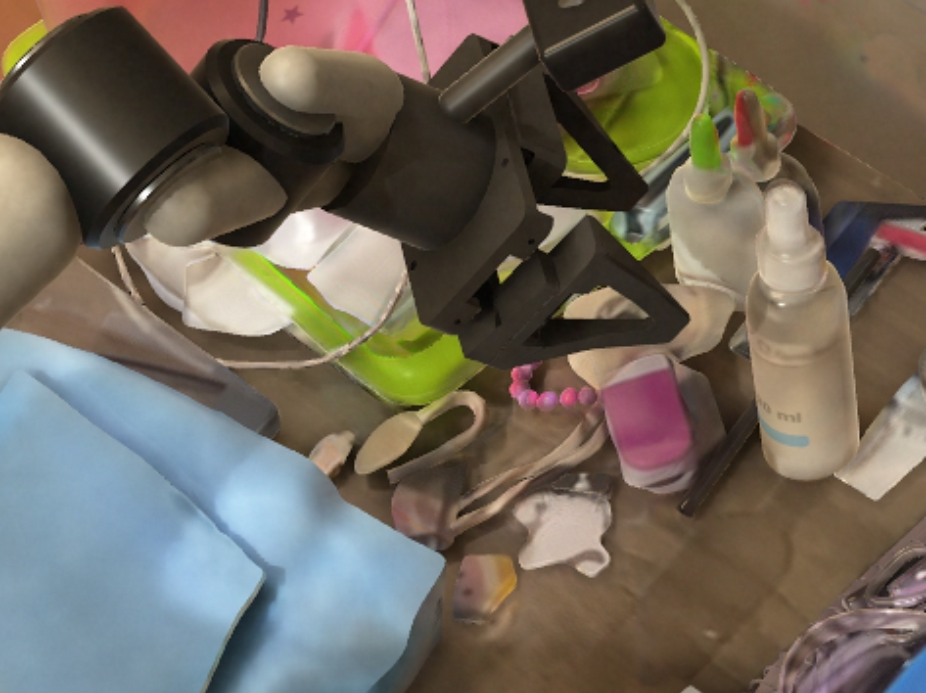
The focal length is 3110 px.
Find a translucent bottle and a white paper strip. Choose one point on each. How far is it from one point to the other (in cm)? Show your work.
Translucent bottle: pixel (799, 365), depth ≈ 122.8 cm
White paper strip: pixel (895, 453), depth ≈ 128.2 cm
Difference in the image plane ≈ 6.0 cm
Depth difference = 128.2 - 122.8 = 5.4 cm
Total distance = √(difference in the image plane² + depth difference²) = √(6.0² + 5.4²) = 8.1 cm
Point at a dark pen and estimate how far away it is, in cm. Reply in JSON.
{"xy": [744, 427], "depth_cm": 129.4}
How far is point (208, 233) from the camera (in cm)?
103.1
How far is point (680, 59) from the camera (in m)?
1.409
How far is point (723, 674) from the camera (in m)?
1.230
